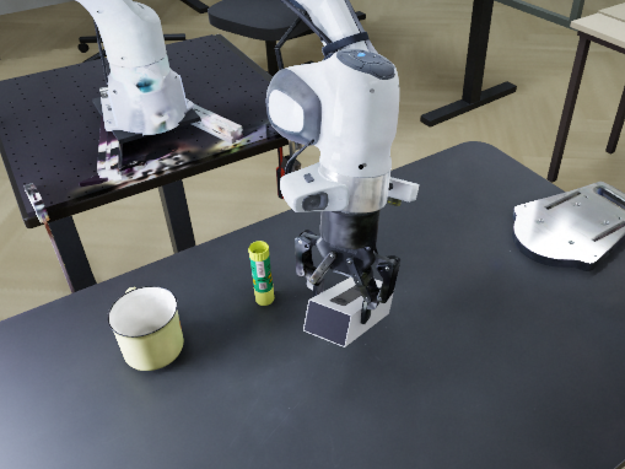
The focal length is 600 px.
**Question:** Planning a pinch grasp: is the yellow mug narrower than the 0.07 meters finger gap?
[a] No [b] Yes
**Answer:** a

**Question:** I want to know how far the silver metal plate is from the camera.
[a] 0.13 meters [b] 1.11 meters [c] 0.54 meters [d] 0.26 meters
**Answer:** b

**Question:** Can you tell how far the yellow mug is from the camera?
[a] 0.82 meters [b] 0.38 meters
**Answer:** a

